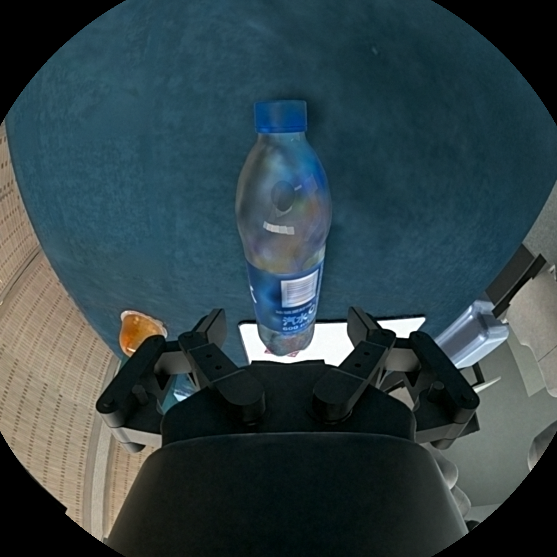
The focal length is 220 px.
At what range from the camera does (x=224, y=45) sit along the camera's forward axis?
0.274 ft

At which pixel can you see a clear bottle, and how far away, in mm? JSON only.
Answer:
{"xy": [284, 179], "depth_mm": 107}

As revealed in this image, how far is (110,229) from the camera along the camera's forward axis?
18.6 cm

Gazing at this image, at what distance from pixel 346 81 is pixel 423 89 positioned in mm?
64

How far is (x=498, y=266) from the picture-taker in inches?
8.62

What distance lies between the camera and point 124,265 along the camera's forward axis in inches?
8.83

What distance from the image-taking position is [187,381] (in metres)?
0.36

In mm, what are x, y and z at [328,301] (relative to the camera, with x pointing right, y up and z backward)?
(62, -29, -268)

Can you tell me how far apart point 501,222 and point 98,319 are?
66.8cm

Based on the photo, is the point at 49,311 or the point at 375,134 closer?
the point at 375,134

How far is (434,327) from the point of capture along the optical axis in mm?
329

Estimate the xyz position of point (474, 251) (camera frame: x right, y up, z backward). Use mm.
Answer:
(255, 35, -203)

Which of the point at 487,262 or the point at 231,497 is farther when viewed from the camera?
the point at 487,262

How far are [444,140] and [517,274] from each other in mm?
368

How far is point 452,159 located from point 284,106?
0.16 m

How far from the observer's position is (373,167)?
150mm

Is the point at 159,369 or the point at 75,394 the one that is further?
the point at 75,394

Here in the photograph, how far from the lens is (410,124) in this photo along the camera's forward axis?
0.390 ft
